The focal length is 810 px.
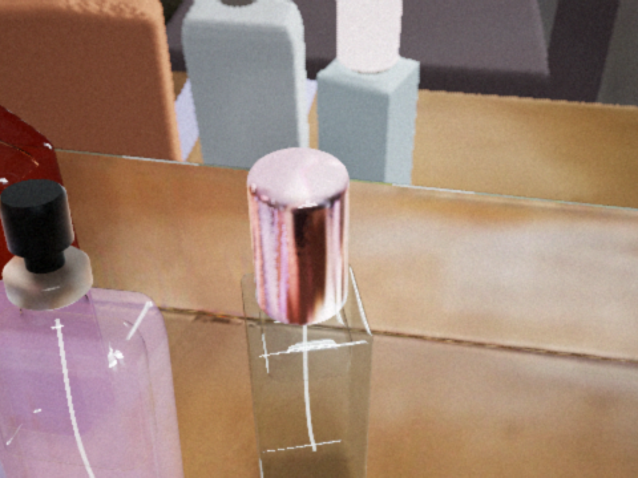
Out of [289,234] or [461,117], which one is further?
[461,117]

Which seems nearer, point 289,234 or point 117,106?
point 289,234

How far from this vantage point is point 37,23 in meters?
0.203

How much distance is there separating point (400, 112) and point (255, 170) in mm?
63

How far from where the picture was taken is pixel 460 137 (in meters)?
0.202

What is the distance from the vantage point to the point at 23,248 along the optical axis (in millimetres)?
144

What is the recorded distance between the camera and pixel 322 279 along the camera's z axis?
0.155m

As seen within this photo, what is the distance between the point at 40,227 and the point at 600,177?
0.134 meters

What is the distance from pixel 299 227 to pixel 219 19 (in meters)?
0.073

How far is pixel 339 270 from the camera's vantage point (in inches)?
6.18

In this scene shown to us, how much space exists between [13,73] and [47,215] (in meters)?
0.088

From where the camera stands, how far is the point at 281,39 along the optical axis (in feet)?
0.636

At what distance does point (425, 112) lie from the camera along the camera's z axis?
19.9 centimetres

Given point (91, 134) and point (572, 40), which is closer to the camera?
point (572, 40)

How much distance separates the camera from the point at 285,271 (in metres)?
0.152

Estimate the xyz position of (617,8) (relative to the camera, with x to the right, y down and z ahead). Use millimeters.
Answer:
(65, -50, 175)

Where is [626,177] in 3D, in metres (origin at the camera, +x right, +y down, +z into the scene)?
(0.077, -0.015, 0.201)

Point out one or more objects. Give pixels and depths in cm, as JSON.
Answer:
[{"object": "pink perfume bottle", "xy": [45, 351], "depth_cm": 15.1}]
